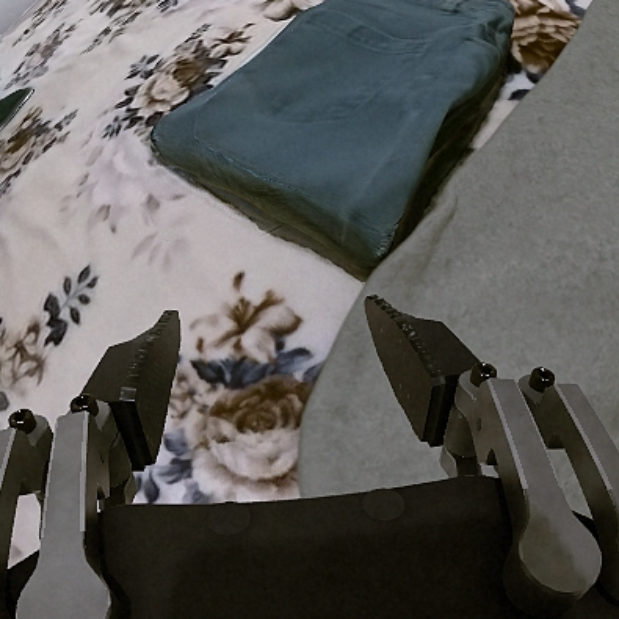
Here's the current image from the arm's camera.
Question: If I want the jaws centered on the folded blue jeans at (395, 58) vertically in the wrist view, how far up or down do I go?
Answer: 14.6 cm up

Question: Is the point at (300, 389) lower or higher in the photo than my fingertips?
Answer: Lower

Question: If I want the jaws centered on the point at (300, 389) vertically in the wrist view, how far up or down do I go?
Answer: 9.7 cm down

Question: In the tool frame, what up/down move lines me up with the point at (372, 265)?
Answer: 1.8 cm down

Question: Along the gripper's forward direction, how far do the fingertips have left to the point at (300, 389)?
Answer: 9.9 cm

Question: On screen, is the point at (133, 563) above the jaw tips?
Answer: No

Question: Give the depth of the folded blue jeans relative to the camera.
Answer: 26.0 cm

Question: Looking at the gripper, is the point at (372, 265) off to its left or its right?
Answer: Right

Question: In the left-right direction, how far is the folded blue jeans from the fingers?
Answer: 11.6 cm right

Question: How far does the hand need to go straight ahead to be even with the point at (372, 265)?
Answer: 12.8 cm

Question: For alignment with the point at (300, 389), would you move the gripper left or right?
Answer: Right

